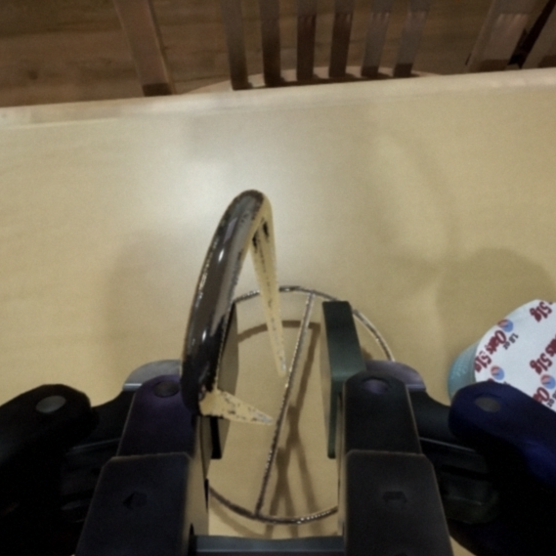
The scene depth at the chair @ (235, 47) is 24.9 in.
Taking depth into account, the metal holder @ (195, 366) and the chair @ (235, 47) are 25.2 in apart.
The direct distance between the spot at pixel (147, 176) and the spot at pixel (338, 343) works out to 13.9 in.
Of the spot at pixel (6, 64) and the spot at pixel (174, 417), the camera is farther from the spot at pixel (6, 64).
The metal holder @ (195, 366) has a depth from the camera of 2.6 in.
Between the spot at pixel (338, 343) and the spot at pixel (436, 151), the lens is nearest to the spot at pixel (338, 343).
As far as I can tell, the spot at pixel (43, 164) is 16.8 in from the camera.
